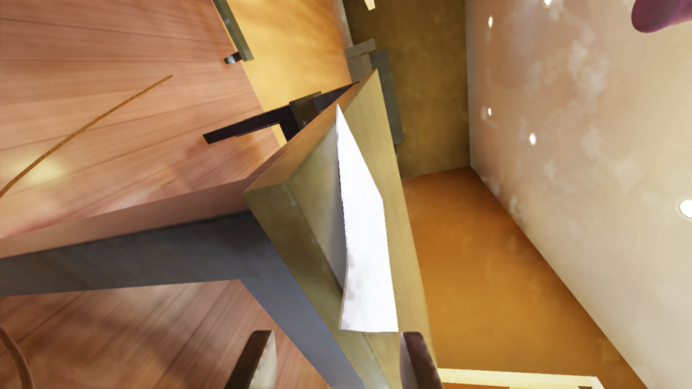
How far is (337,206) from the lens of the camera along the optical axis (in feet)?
0.45

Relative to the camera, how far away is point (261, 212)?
0.10 metres

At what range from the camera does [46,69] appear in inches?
20.51

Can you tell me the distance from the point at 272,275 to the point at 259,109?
1.37 metres

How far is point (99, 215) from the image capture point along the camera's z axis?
24.0 centimetres

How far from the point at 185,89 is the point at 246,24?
791 mm

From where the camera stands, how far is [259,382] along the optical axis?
0.225 feet

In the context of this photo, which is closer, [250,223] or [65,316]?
[250,223]

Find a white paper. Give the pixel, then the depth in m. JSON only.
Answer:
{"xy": [364, 300], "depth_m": 0.137}

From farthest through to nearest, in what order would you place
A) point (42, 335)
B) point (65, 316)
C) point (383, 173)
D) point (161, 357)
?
point (161, 357), point (65, 316), point (42, 335), point (383, 173)

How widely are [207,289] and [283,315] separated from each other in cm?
80.1

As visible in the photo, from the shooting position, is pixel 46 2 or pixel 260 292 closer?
pixel 260 292

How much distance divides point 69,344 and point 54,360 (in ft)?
0.09

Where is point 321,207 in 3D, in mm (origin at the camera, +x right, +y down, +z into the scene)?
(-13, 7, 113)

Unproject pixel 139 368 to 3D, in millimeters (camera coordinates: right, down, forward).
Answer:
(-566, 475, 584)

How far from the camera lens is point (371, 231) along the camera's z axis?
0.21 meters

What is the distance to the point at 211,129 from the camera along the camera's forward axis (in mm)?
947

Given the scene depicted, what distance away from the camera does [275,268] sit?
0.493ft
